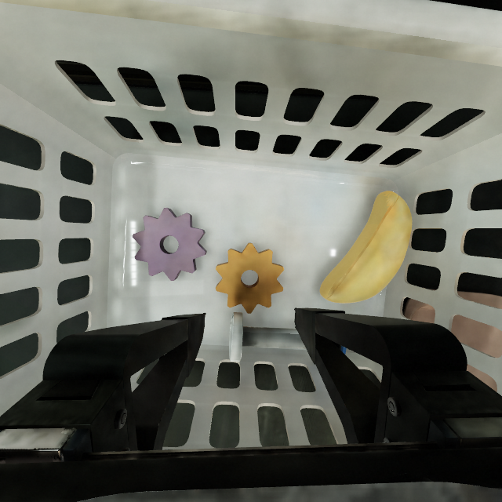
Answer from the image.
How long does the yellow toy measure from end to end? 8.3 cm
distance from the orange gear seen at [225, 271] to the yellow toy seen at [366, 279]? 10.1 cm
